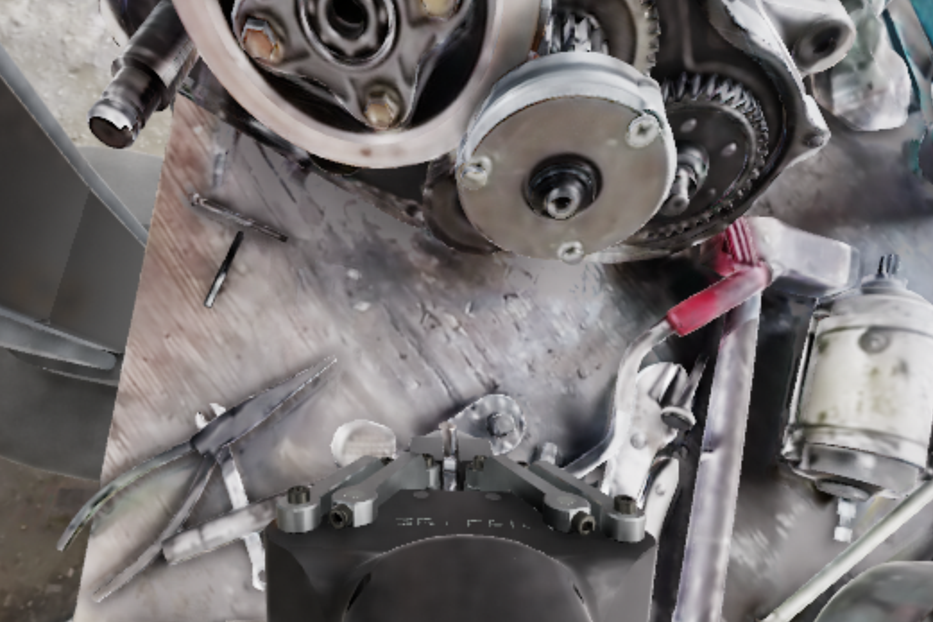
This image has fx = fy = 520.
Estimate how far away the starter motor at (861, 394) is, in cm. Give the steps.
True size ~ 12.8 cm
Opposite edges: (814, 305), (913, 491)
Size in the image = sqrt((913 - 814)**2 + (491 - 305)**2) = 211 px
Distance from the camera = focal length * true size / size in the image = 520 * 12.8 / 211 = 31.5 cm
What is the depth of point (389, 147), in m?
0.19
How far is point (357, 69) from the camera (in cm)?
16.4
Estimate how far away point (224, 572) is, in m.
0.32
